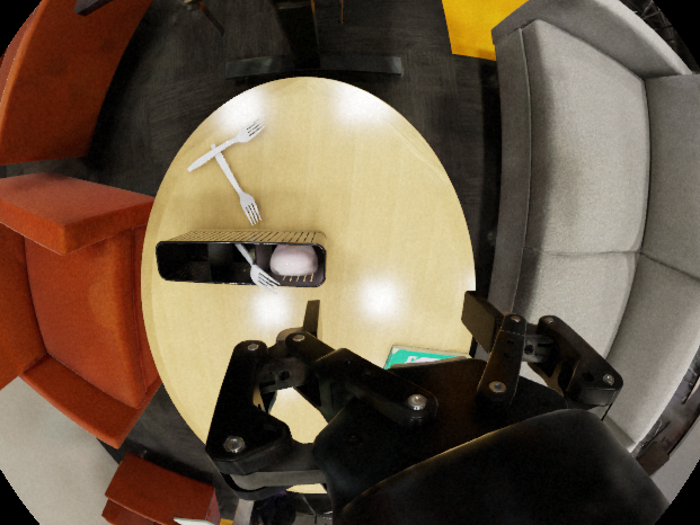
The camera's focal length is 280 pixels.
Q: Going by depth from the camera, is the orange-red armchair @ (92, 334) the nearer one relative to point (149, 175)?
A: Yes
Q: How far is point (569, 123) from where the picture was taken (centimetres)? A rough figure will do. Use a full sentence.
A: Point (569, 123) lies at roughly 52 cm from the camera.
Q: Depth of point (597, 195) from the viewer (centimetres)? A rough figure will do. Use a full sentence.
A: Point (597, 195) lies at roughly 57 cm from the camera.
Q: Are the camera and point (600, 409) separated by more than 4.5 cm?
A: Yes
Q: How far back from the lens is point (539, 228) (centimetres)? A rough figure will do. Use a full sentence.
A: The depth of point (539, 228) is 64 cm.
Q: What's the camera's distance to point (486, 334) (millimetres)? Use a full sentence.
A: Point (486, 334) lies at roughly 130 mm from the camera.
